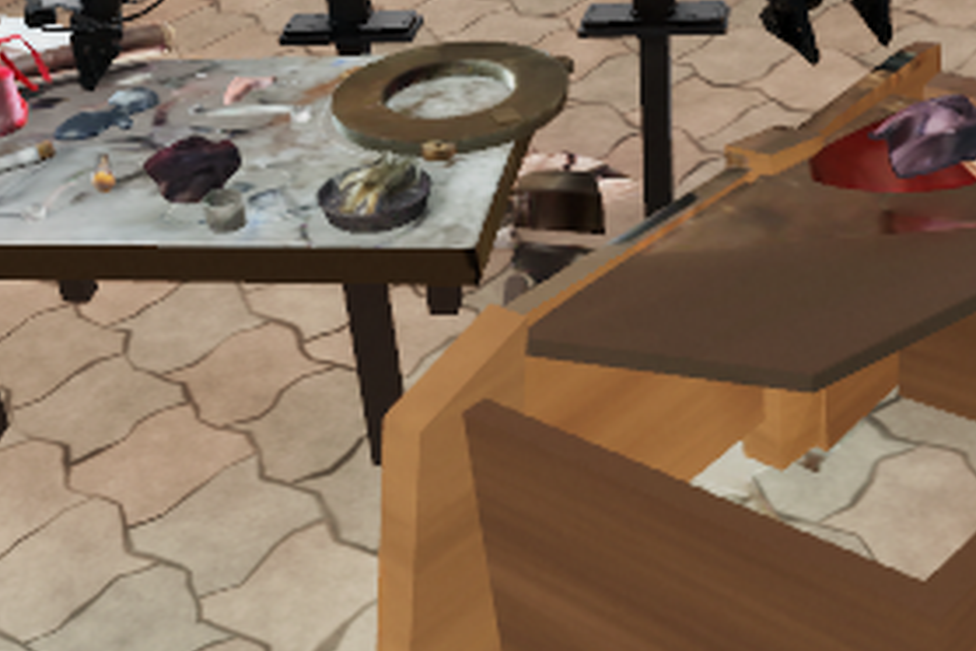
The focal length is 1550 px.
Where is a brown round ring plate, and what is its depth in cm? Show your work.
Location: (365, 92)
Edges: (328, 101), (565, 101)
Size in pixels = 565 - 328 = 237 px
Real size ~ 32.3 cm
Distance = focal length * real size / size in pixels = 1550 * 32.3 / 237 = 211.2 cm
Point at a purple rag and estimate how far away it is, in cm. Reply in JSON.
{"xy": [914, 152], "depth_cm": 158.8}
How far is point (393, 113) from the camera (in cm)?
205.6
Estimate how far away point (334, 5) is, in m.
2.322
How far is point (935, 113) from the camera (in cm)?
160.9
